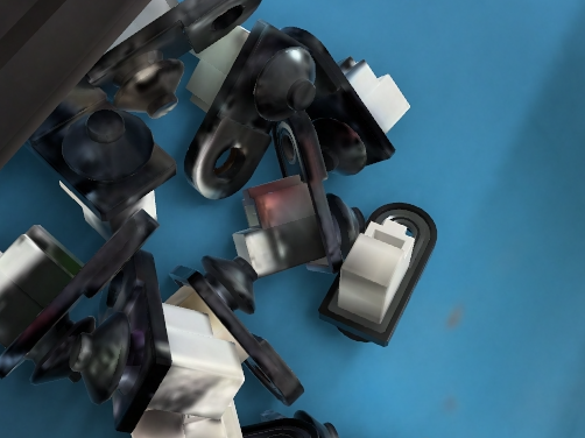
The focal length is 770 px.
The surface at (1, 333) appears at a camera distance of 6.2 inches.
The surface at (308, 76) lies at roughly 7.2 inches from the camera.
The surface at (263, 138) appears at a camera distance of 7.7 inches.
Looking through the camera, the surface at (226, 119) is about 7.2 inches away.
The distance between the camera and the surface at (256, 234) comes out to 7.6 inches.
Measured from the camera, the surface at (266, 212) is 7.7 inches away.
